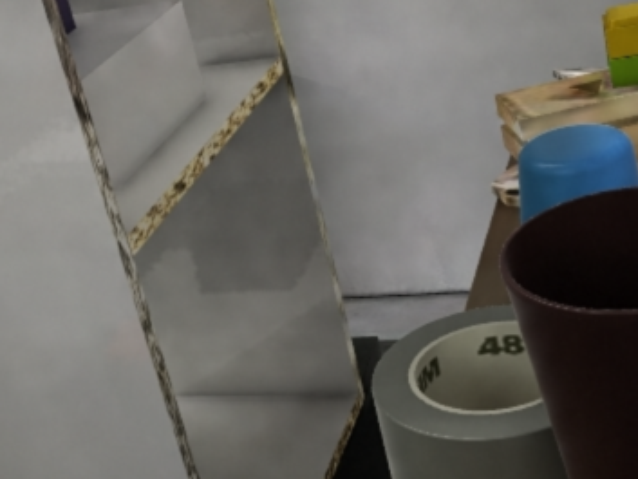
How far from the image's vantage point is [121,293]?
2.146 ft

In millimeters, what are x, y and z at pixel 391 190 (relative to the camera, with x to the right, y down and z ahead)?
(123, -83, 2080)

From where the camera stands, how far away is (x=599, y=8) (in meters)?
1.840

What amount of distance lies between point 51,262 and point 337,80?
4.567ft

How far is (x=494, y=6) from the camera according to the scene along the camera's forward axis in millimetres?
1881

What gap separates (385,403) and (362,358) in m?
0.576

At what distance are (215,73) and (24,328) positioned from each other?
0.283m

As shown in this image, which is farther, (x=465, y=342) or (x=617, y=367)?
(x=465, y=342)

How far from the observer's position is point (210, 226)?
3.211 ft

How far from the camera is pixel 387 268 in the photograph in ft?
7.073

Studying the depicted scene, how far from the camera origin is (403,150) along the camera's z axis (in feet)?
6.688

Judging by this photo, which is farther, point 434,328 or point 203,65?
point 203,65

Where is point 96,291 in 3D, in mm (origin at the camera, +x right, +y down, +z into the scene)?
(-121, 29, 658)

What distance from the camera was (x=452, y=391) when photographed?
0.567m

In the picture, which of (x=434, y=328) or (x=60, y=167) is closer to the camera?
(x=434, y=328)

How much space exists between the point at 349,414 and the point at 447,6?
41.44 inches

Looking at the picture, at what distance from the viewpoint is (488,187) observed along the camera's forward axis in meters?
2.028
